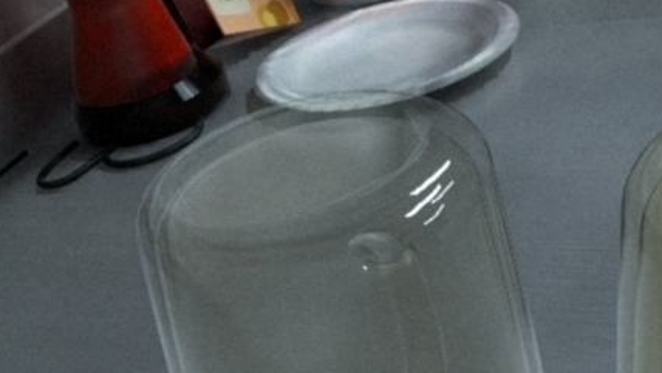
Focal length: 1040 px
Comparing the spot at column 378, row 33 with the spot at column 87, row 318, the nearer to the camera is the spot at column 87, row 318.
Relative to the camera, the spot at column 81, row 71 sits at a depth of 36.0 in.
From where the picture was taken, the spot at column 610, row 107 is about 31.0 in away.
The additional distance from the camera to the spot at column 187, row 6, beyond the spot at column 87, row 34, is 5.4 in.
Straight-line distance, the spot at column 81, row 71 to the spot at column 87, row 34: 1.4 in.
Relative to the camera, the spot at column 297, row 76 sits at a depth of 38.3 in.
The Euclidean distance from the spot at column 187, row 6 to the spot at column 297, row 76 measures 5.8 in.
